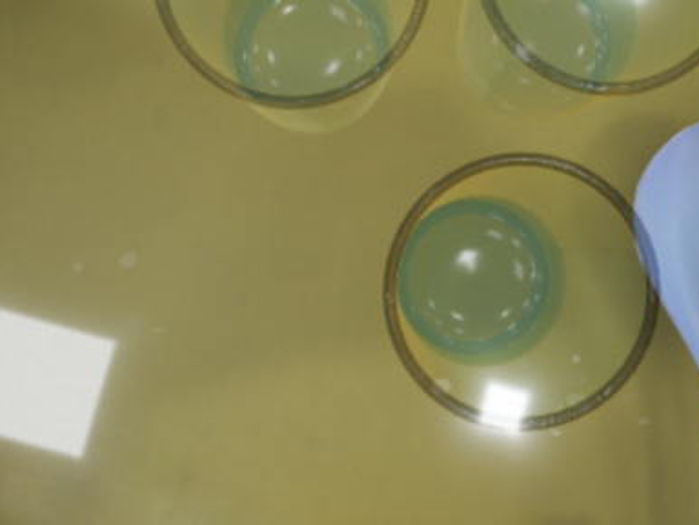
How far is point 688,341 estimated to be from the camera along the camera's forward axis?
21.3 centimetres

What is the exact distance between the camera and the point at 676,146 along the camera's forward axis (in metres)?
0.218

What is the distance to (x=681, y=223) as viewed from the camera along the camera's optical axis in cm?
22.4

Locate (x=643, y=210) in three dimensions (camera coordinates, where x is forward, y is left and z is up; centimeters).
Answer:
(21.6, -7.6, 1.3)

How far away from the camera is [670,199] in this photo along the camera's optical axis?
0.223 meters

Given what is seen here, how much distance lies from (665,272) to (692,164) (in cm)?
3.0

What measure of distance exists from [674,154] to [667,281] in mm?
33

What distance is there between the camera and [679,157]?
0.221 m

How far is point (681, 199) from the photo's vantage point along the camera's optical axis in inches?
8.81

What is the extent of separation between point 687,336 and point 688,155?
0.048m

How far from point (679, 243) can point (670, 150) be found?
0.99 inches

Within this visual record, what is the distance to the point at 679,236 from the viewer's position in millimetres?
224

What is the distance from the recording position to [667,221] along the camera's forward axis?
0.223 metres

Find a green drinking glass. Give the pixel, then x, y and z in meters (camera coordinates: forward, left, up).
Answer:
[486, 308], at (0.219, -0.036, -0.012)

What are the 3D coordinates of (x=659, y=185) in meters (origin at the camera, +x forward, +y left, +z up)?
(0.221, -0.082, 0.020)
